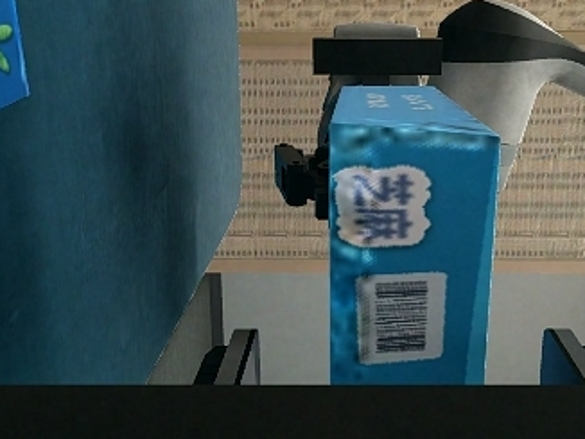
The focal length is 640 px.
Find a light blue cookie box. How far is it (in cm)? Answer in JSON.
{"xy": [392, 284], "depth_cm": 19.4}
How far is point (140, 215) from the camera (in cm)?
50.8
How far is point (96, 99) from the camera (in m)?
0.41
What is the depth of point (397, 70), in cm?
45.0
